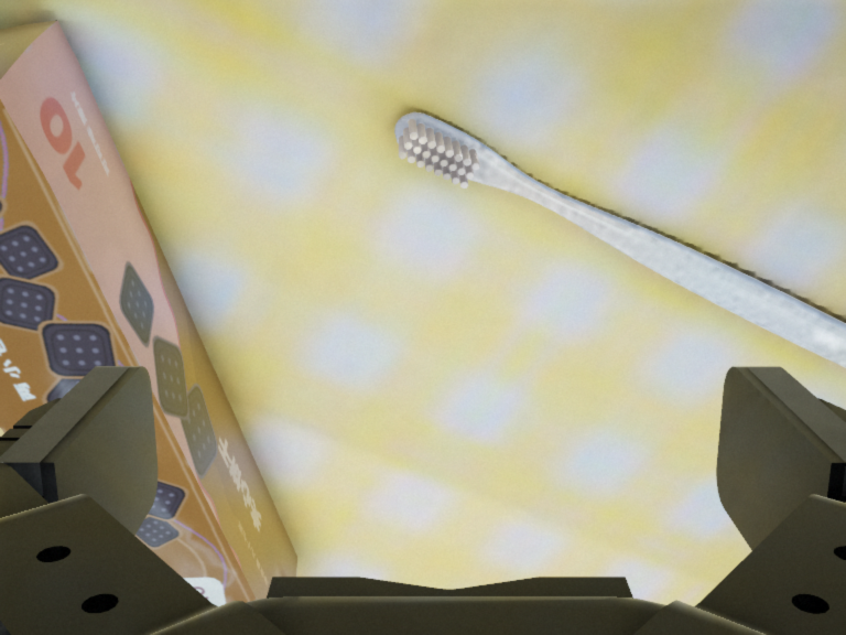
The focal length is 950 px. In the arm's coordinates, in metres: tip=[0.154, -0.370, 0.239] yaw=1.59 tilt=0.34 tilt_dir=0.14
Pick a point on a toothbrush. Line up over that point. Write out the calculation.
Toothbrush: at (812, 323)
Spot straight below the gripper: (407, 59)
Offset right in the picture ≈ 0.139 m
Offset up in the picture ≈ -0.094 m
Picture right, in the arm's axes = (cos(yaw), sin(yaw)) = (cos(1.59), sin(1.59)) = (-0.019, 1.000)
Picture up, in the arm's axes = (-sin(yaw), cos(yaw)) = (-1.000, -0.019)
Move = offset right × picture right + offset up × picture up = 0.139 × (-0.019, 1.000) + (-0.094) × (-1.000, -0.019) = (0.091, 0.141) m
Goal = tip + move = (0.154, -0.370) + (0.091, 0.141) = (0.245, -0.229) m
Distance to move = √(0.091² + 0.141²) = 0.168 m
Already lined up (within 0.02 m)? 0.168 ≥ 0.02, so no
